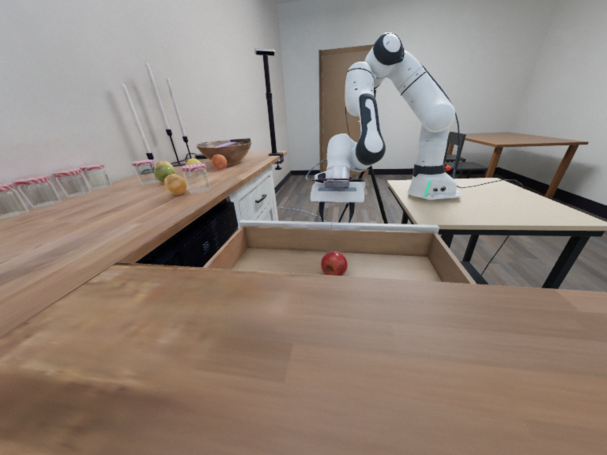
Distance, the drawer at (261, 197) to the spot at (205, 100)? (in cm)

113.6

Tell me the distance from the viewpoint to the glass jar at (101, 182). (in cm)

93.7

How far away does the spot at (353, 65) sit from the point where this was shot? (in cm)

81.7

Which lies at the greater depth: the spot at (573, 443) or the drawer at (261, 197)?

drawer at (261, 197)

